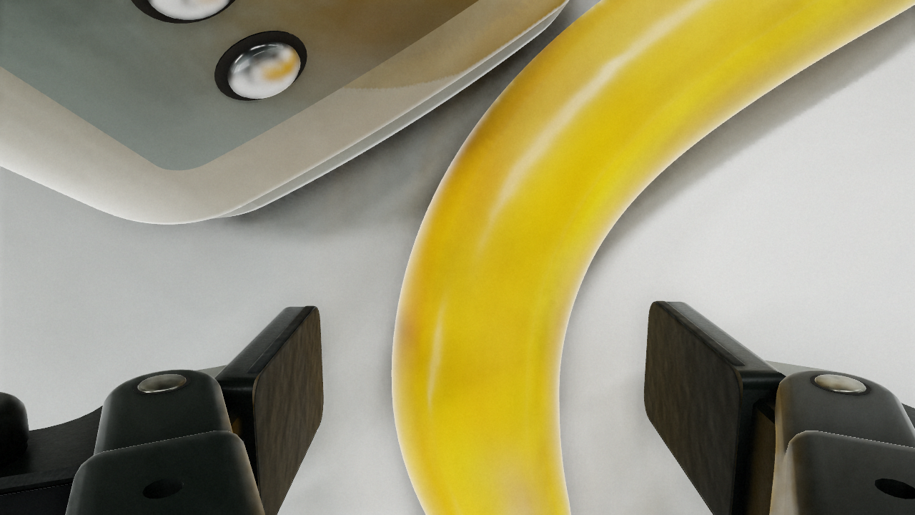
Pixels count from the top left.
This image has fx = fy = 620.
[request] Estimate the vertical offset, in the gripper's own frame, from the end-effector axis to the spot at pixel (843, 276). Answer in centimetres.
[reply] 1.0 cm up
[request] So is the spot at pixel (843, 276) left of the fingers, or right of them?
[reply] right
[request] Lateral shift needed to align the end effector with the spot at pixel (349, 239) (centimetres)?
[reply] 3.1 cm to the left
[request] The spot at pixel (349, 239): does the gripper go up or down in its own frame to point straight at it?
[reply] up
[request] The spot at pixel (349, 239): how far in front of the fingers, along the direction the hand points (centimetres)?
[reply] roughly 3.7 cm
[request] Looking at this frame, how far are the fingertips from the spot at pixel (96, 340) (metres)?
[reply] roughly 0.101 m
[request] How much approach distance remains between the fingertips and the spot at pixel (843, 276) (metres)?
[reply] roughly 0.019 m
